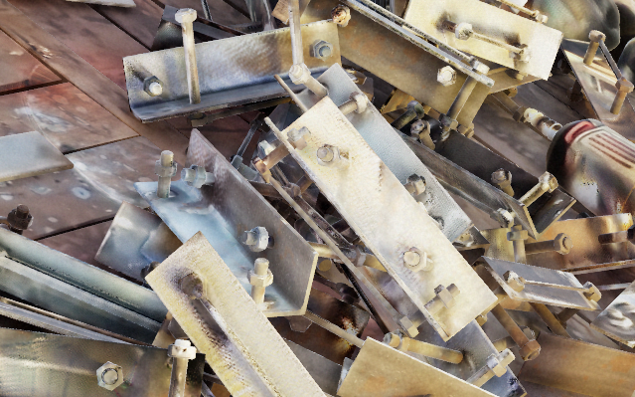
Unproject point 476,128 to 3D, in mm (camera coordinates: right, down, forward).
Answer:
(128, -56, 1631)

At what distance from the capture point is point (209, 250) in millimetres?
1076

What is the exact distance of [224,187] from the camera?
4.031 feet

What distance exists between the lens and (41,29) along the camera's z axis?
150.0cm

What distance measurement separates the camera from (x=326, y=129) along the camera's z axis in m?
1.237

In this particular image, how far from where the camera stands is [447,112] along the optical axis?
148.4cm

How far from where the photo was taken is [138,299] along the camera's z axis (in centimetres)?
117.0

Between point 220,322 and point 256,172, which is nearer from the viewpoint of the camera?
point 220,322

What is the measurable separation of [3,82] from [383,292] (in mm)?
331

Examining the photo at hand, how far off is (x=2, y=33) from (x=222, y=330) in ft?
1.577

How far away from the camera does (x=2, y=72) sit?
4.683 feet

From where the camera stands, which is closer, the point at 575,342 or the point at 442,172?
the point at 575,342

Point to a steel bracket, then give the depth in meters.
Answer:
(68,364), 1.064 meters

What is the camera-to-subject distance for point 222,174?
123.0cm

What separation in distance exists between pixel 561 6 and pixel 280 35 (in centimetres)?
38.7

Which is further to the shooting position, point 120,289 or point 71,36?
point 71,36

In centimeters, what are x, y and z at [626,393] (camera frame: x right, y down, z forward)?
(20.3, 12.8, 132.7)

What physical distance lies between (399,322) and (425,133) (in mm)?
318
